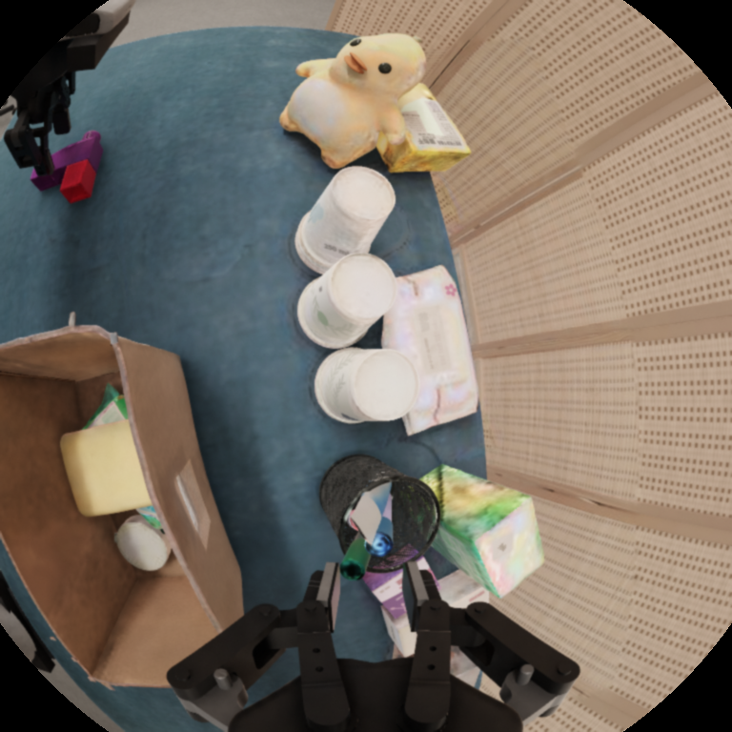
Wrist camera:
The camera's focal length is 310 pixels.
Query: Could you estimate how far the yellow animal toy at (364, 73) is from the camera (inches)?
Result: Approx. 8.4 inches.
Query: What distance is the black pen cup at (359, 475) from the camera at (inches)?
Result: Approx. 9.5 inches.
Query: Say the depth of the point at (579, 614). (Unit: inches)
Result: Approx. 19.4 inches.
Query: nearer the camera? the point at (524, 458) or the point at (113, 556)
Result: The point at (113, 556).
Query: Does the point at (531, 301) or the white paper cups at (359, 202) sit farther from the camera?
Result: The point at (531, 301).
